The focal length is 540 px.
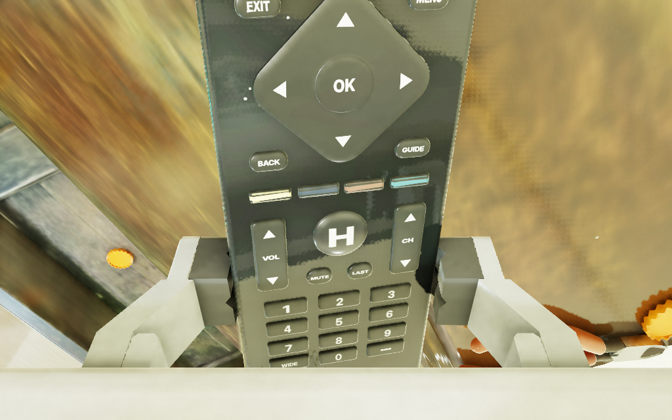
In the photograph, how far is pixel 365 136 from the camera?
115mm

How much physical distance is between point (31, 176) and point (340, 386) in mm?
614

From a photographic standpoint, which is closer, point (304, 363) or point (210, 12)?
point (210, 12)

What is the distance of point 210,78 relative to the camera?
0.102 metres

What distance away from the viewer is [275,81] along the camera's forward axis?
10.4cm

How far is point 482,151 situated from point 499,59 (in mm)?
39

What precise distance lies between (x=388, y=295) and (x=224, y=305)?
0.140 feet

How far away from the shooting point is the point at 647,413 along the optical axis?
94mm

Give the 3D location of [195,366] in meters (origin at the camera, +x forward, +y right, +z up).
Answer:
(0.872, -0.224, -0.251)

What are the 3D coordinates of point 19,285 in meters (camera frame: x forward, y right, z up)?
(0.624, -0.363, -0.086)

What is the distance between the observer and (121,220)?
47.9 cm

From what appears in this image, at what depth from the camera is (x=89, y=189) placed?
1.494 feet

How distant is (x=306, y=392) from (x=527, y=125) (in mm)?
157

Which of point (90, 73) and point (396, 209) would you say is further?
point (90, 73)

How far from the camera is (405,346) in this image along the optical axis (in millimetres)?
159

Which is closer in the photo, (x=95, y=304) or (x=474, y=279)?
(x=474, y=279)

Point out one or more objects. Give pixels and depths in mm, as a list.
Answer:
- yellow scalloped disc (113, 255): 698 mm

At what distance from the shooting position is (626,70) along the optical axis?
20.5 cm
